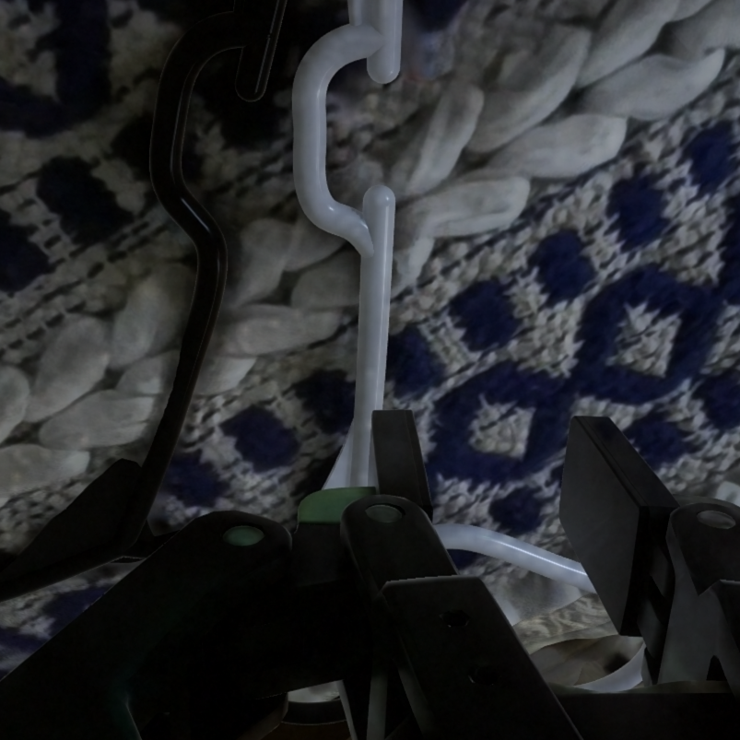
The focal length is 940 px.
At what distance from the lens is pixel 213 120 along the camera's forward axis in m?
0.193

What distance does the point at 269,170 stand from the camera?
7.85 inches

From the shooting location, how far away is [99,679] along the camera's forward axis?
0.089m

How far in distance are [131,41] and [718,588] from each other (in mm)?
147

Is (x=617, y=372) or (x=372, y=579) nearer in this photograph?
(x=372, y=579)

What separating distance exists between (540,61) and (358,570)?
12.8 cm

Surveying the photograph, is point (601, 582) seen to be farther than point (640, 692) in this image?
Yes

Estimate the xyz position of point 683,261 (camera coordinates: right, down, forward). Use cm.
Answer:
(7.6, -2.6, 23.1)

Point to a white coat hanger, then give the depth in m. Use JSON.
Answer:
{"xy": [374, 17], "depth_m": 0.173}

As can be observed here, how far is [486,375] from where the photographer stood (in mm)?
236

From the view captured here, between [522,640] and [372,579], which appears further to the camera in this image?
[522,640]

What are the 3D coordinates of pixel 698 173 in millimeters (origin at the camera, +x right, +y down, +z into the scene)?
(76, -45, 220)

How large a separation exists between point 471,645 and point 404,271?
0.435 ft

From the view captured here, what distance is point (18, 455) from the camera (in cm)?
22.6

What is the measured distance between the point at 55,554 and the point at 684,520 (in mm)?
179

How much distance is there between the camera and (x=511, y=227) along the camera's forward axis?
0.214 metres

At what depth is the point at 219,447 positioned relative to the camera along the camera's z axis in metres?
0.235

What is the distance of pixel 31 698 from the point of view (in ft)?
0.281
